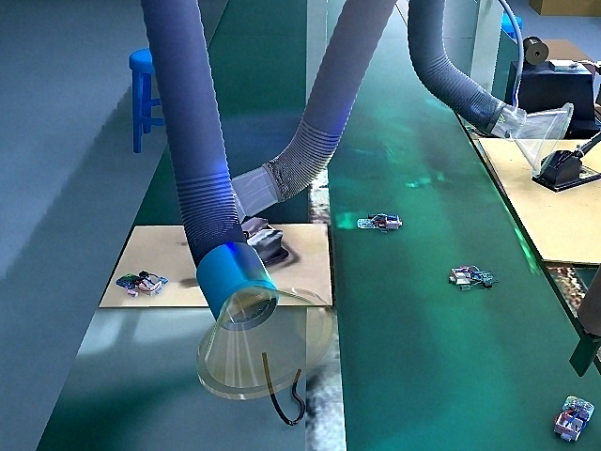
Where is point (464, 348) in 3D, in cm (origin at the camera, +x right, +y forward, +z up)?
(25.7, 109.3, -19.2)

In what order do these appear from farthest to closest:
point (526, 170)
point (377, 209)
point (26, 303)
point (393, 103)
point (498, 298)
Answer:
point (26, 303) > point (393, 103) > point (526, 170) > point (377, 209) > point (498, 298)

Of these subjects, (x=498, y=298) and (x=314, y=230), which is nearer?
(x=498, y=298)

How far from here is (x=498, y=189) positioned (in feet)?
5.179

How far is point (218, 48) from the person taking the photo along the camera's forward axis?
251.2 centimetres

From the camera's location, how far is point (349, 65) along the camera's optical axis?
1124mm

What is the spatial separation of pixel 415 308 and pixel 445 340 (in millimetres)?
91

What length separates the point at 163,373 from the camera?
1.028m

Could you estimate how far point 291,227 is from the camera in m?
1.392

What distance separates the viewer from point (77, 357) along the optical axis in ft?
3.467

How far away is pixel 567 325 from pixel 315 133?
1.723ft

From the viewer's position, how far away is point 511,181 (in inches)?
62.00

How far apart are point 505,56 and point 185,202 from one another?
1.837m

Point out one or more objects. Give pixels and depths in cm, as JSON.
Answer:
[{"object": "circuit board assembly", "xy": [571, 427], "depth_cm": 94.6}]

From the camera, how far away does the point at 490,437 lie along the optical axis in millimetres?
934

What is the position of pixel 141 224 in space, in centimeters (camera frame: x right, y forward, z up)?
(-32.2, 140.9, 0.3)

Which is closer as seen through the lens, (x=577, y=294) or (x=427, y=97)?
(x=577, y=294)

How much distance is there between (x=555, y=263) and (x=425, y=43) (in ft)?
1.761
